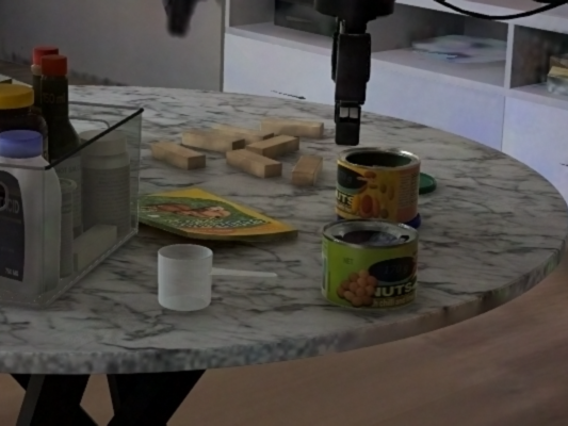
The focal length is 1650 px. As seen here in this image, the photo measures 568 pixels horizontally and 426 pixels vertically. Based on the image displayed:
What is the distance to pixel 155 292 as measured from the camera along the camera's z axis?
1.462 meters

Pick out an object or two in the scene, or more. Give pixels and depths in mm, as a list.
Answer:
- measuring cup (179, 271): 1401 mm
- wooden block (241, 158): 1879 mm
- clear organizer (76, 194): 1446 mm
- counting book (206, 210): 1691 mm

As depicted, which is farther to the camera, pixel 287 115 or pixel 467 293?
pixel 287 115

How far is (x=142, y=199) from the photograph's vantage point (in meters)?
1.726

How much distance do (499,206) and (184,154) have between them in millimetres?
365

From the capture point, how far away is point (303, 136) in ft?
6.718

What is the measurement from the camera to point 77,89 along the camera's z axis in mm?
2275

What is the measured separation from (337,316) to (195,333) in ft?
0.427

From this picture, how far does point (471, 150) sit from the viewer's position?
201.3 cm

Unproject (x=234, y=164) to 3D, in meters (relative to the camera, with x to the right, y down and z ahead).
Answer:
(-0.056, -0.056, 1.891)

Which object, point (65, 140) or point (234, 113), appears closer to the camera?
point (65, 140)

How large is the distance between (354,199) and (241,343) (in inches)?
13.90

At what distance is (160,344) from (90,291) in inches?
5.74

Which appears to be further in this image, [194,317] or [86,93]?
[86,93]

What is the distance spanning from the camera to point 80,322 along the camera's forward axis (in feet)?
4.532

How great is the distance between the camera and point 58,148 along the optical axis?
4.998 ft

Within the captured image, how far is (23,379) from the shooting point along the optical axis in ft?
6.186

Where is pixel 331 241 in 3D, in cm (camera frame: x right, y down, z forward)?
(4.2, 2.4, 142.9)
